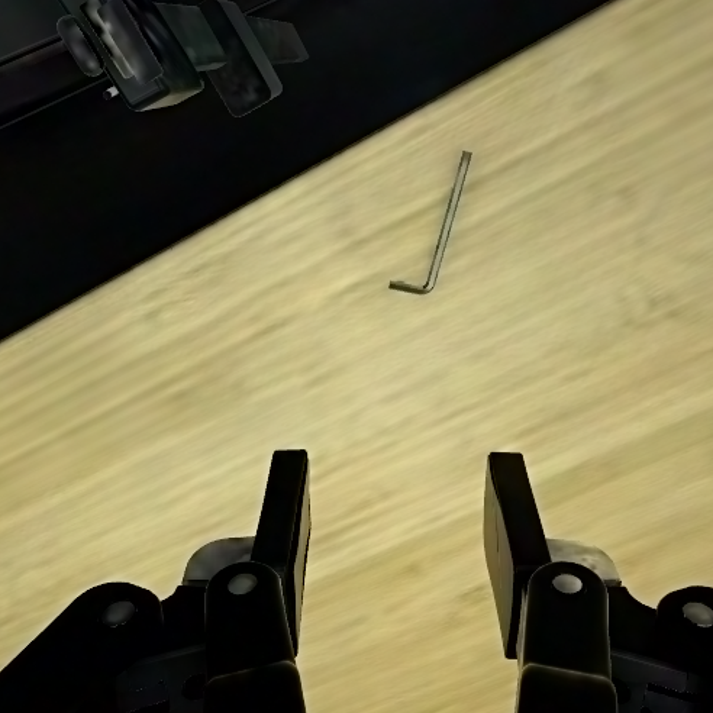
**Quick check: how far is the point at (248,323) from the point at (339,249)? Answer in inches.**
1.9in

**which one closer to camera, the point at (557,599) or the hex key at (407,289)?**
The point at (557,599)

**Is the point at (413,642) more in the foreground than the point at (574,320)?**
No

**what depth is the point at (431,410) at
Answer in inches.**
12.3in

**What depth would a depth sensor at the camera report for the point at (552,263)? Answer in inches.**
11.4in

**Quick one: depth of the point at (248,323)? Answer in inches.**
12.0in

